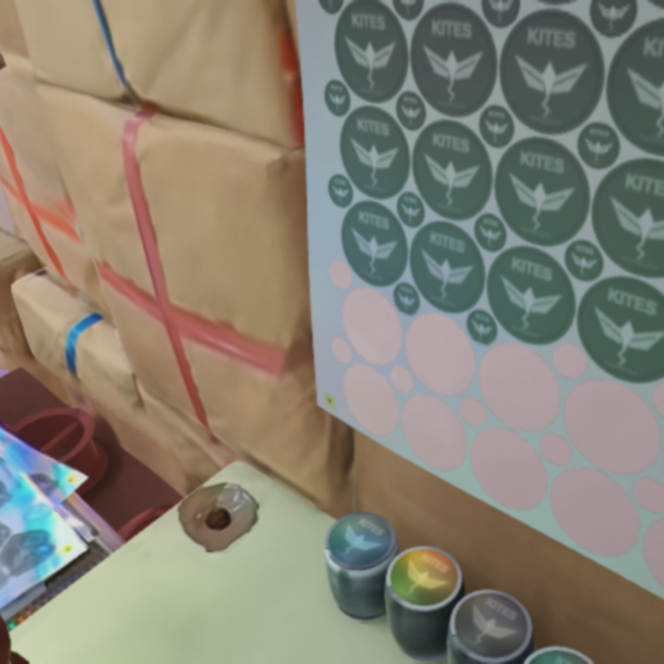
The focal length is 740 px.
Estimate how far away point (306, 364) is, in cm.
58.8
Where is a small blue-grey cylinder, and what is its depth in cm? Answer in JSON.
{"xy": [364, 560], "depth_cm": 54.8}
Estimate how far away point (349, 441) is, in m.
0.653
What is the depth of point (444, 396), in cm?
41.9
